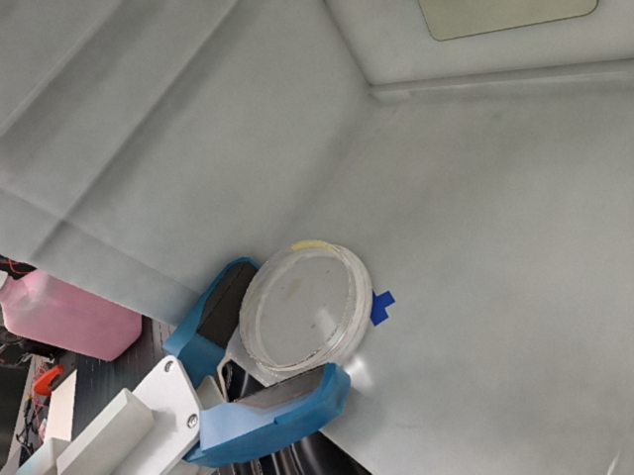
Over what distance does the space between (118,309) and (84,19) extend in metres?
0.411

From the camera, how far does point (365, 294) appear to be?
0.236 meters

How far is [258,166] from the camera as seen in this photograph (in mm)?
290

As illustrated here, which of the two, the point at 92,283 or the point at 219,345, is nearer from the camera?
the point at 92,283

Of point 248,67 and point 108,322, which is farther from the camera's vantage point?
point 108,322

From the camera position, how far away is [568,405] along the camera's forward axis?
0.515 feet

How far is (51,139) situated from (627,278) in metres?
0.293

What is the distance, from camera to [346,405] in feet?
0.693

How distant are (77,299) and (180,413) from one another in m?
0.342

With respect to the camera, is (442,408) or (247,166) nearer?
(442,408)

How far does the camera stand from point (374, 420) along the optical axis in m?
0.198

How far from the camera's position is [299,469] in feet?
0.936

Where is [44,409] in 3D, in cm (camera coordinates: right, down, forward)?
(-76.4, 48.1, 103.5)

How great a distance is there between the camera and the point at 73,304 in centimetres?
45.8

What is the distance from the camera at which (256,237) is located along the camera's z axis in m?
0.303

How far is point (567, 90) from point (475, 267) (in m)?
0.139

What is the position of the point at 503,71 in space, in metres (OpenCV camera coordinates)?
(0.136, -0.121, 0.269)
